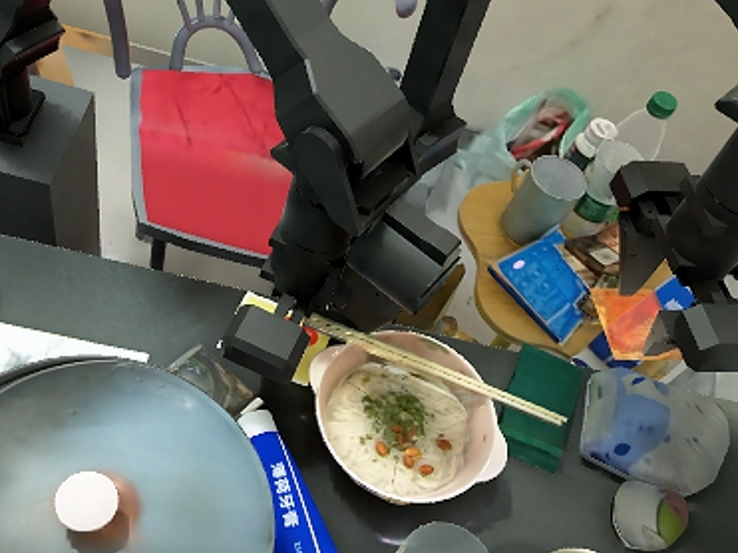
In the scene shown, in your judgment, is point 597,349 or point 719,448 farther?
point 597,349

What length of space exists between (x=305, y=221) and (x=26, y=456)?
24.3 cm

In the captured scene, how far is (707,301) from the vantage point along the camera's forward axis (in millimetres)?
586

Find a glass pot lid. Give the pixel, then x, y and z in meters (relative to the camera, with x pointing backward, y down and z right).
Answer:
[68,514], at (-0.445, 0.139, -0.176)

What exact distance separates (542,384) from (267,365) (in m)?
0.311

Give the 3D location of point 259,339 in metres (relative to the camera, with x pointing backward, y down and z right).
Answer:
(-0.595, 0.048, -0.083)

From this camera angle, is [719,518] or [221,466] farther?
[719,518]

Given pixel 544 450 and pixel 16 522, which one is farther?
pixel 544 450

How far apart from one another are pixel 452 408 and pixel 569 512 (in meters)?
0.143

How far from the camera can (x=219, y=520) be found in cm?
50.0

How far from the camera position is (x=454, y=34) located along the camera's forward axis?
64.1 centimetres

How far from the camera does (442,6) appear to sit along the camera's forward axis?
635mm

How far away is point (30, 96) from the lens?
31.15 inches

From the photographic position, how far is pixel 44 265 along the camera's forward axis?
0.720 metres

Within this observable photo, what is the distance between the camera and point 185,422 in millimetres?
535

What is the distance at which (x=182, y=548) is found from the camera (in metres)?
0.480

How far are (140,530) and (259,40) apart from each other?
0.313 metres

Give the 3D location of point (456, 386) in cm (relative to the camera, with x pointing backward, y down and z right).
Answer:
(-69.1, 9.6, 7.6)

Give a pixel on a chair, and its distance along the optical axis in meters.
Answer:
[122, 50], 1.293 meters
